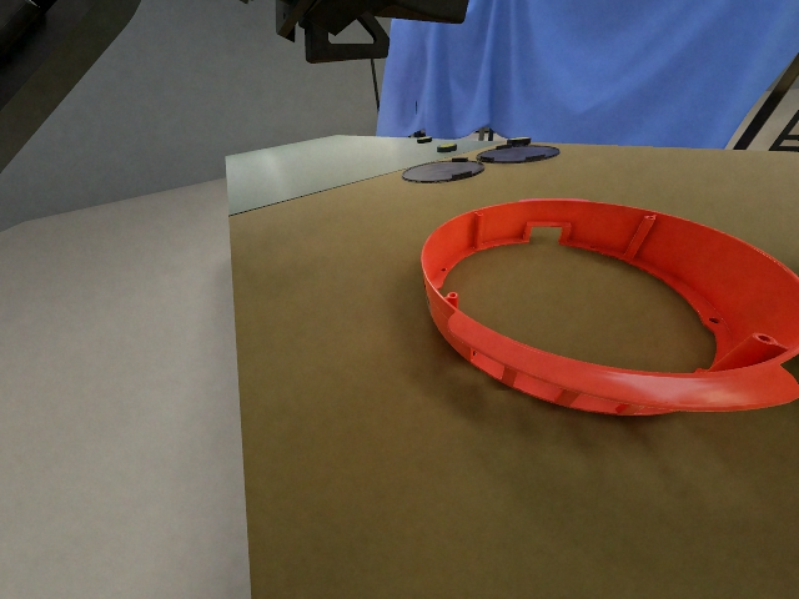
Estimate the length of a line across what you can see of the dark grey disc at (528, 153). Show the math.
Real size: about 20.8 cm
Edge pixels: (480, 153), (560, 153)
Size in pixels = 560 - 480 = 80 px
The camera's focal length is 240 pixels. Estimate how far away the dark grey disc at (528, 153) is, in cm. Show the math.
Depth = focal length * real size / size in pixels = 240 * 20.8 / 80 = 62.4 cm
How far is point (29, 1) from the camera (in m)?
0.093
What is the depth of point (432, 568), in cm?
9.6
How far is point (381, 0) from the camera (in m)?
0.124
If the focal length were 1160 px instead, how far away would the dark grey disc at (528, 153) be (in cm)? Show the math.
Depth = focal length * real size / size in pixels = 1160 * 20.8 / 80 = 301.6 cm
